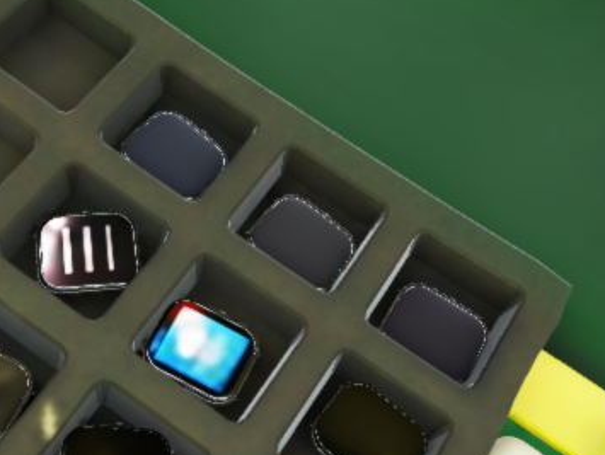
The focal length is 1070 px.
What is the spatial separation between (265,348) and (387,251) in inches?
2.99

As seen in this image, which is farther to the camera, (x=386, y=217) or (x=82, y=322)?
(x=386, y=217)

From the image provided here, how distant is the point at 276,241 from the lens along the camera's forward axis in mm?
532

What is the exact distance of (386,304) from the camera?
543mm

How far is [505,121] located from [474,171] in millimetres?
41

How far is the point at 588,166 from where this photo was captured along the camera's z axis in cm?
62.3

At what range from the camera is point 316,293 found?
1.677ft

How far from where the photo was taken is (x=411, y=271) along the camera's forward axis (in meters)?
0.553

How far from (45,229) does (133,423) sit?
101 mm

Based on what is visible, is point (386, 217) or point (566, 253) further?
point (566, 253)

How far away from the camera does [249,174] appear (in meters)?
0.533

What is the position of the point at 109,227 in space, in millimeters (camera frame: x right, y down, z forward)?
(-93, 0, 519)

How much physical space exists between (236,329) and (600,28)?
32.1 centimetres

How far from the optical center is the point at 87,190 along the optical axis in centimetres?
53.1

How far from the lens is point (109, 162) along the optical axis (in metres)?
0.521

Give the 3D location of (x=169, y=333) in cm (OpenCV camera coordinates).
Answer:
(-6.2, 4.9, 50.2)

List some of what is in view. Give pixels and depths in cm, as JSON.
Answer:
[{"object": "dark watch", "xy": [345, 440], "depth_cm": 49.6}]
